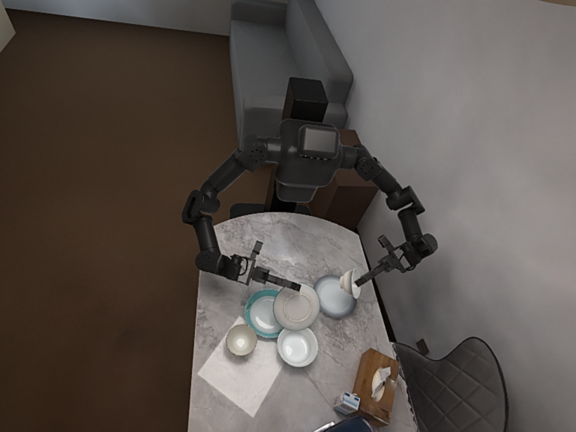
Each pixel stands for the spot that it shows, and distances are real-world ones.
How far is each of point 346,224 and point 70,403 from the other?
2019 mm

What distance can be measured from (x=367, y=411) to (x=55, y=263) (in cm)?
203.6

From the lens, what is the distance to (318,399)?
45.27 inches

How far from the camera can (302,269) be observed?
4.834 feet

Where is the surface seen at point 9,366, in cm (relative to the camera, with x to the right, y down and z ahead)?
(-145.8, 78.7, 165.5)

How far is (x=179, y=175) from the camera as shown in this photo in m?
2.69

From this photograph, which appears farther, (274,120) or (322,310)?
(274,120)

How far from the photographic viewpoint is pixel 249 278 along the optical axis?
46.58 inches

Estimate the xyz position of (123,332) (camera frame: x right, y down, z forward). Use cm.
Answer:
(-96.6, 68.4, 185.5)

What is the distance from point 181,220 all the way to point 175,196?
0.25 meters

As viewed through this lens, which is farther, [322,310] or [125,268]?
[125,268]

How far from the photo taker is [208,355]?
3.850 ft

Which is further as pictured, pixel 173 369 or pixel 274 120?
pixel 274 120

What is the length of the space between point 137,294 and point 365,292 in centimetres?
143.0

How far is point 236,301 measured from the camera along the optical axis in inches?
52.01

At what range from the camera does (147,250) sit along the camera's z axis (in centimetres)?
220.8

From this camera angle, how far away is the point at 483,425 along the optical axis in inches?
44.05
